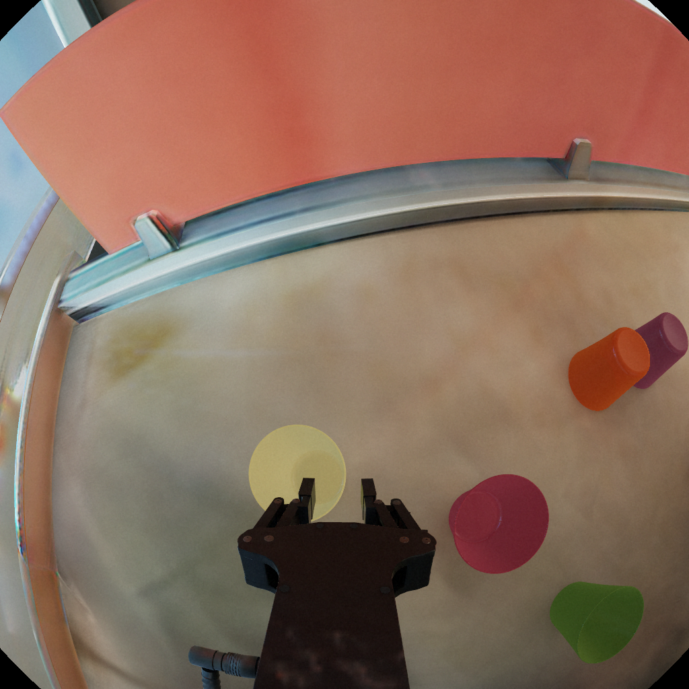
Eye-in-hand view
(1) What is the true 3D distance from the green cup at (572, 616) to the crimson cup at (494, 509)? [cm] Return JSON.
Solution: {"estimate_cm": 13.8}
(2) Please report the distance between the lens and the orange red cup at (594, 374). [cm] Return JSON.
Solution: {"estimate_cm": 24.9}
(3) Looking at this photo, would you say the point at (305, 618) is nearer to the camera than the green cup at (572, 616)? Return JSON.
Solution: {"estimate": true}
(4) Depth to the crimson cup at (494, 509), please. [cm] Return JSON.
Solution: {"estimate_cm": 25.1}
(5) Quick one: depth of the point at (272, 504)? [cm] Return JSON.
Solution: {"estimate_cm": 15.6}
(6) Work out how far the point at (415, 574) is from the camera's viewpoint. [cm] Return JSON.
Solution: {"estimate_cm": 11.0}
